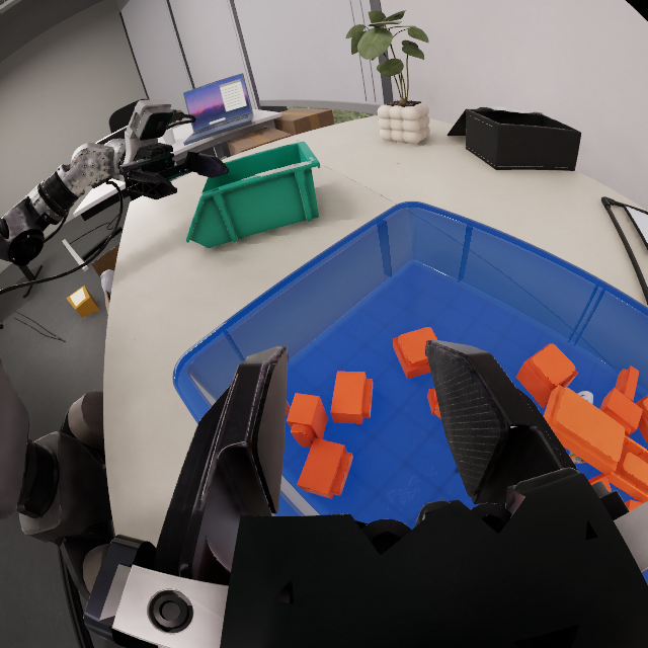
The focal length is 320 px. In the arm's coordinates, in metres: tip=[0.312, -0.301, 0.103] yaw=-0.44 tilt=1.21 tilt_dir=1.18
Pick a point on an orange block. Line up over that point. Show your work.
Orange block: pixel (308, 416)
Going straight down, the gripper lands at: (371, 454)
Gap right in the image ≈ -0.033 m
Gap up in the image ≈ 0.016 m
Image right, in the arm's axes = (cos(yaw), sin(yaw)) = (cos(-0.44), sin(-0.44)) = (0.905, -0.426)
Image up, in the arm's axes = (-sin(yaw), cos(yaw)) = (0.426, 0.905)
Move = gap right · image right + gap up · image up = -0.033 · (0.905, -0.426) + 0.016 · (0.426, 0.905) = (-0.023, 0.029) m
Target = tip + move = (0.312, -0.301) + (-0.023, 0.029) = (0.289, -0.272) m
Length of the move = √((-0.023)² + 0.029²) = 0.037 m
Lined up to begin with (within 0.02 m)? 0.037 ≥ 0.02, so no
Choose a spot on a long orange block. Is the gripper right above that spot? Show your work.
Long orange block: pixel (569, 425)
Going straight down, the gripper lands at: (371, 454)
Gap right in the image ≈ 0.116 m
Gap up in the image ≈ -0.017 m (measured parallel to the ground, though from here the point appears above the landing spot)
Image right, in the arm's axes = (cos(yaw), sin(yaw)) = (cos(-0.44), sin(-0.44)) = (0.905, -0.426)
Image up, in the arm's axes = (-sin(yaw), cos(yaw)) = (0.426, 0.905)
Move = gap right · image right + gap up · image up = 0.116 · (0.905, -0.426) + (-0.017) · (0.426, 0.905) = (0.098, -0.065) m
Target = tip + move = (0.312, -0.301) + (0.098, -0.065) = (0.410, -0.366) m
Length of the move = √(0.098² + (-0.065)²) = 0.118 m
Lined up (within 0.02 m)? 0.118 ≥ 0.02, so no
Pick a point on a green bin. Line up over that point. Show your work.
Green bin: pixel (249, 211)
Going straight down, the gripper lands at: (371, 454)
Gap right in the image ≈ -0.111 m
Gap up in the image ≈ 0.286 m
Image right, in the arm's axes = (cos(yaw), sin(yaw)) = (cos(-0.44), sin(-0.44)) = (0.905, -0.426)
Image up, in the arm's axes = (-sin(yaw), cos(yaw)) = (0.426, 0.905)
Move = gap right · image right + gap up · image up = -0.111 · (0.905, -0.426) + 0.286 · (0.426, 0.905) = (0.021, 0.306) m
Target = tip + move = (0.312, -0.301) + (0.021, 0.306) = (0.333, 0.005) m
Length of the move = √(0.021² + 0.306²) = 0.307 m
Lined up to begin with (within 0.02 m)? 0.307 ≥ 0.02, so no
